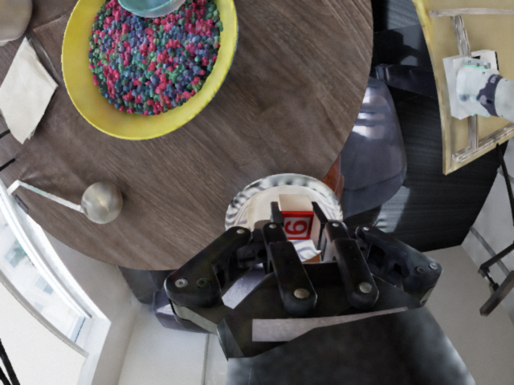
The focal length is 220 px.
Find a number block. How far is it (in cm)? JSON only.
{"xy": [302, 222], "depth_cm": 15.2}
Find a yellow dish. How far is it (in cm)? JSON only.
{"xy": [73, 45], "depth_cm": 13.0}
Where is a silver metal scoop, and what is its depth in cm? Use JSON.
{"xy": [98, 199], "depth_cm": 24.8}
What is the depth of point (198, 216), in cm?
31.8
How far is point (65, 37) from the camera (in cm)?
11.6
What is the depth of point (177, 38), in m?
0.154
